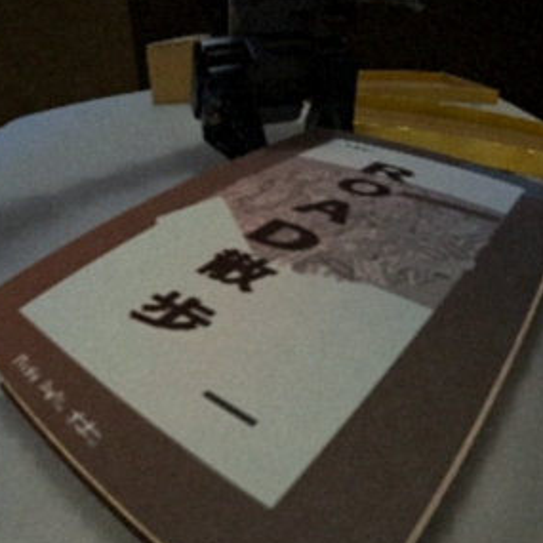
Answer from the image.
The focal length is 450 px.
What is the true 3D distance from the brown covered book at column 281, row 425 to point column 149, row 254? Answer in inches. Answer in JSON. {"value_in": 3.3}
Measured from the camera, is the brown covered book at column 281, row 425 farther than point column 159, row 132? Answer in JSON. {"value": false}
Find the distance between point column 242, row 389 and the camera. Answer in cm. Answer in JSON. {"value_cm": 9.6}
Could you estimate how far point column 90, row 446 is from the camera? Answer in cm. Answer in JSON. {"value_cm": 8.5}
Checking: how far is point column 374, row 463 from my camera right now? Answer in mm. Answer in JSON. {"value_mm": 77}
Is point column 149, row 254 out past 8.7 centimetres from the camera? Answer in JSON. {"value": true}
